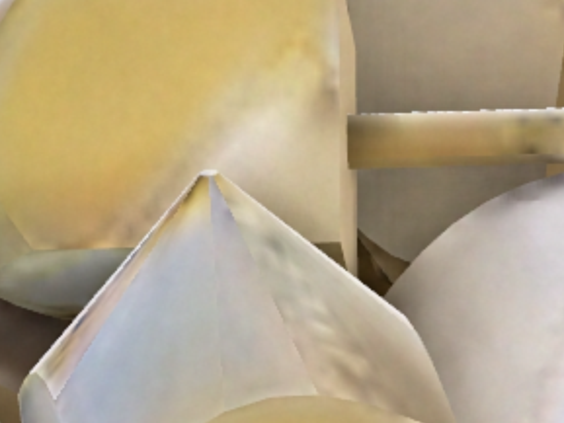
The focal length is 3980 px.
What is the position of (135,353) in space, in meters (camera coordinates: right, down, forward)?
(-0.014, 0.014, 0.381)

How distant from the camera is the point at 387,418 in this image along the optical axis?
38.0cm

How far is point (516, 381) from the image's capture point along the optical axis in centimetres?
40.2

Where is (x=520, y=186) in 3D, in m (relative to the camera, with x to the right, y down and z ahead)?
(0.025, -0.003, 0.418)

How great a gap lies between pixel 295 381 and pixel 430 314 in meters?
0.037

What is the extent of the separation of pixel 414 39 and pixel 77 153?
5.7 cm

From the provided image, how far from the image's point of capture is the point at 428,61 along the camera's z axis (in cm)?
44.5

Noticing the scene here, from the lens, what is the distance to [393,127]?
41.4cm

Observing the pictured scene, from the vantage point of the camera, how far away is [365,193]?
45.1cm

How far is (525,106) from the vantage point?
43.7cm

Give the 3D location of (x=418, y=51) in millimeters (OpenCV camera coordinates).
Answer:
(15, -18, 446)

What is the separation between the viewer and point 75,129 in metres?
0.404

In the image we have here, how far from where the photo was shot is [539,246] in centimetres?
41.2

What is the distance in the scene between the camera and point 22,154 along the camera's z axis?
40.4 cm
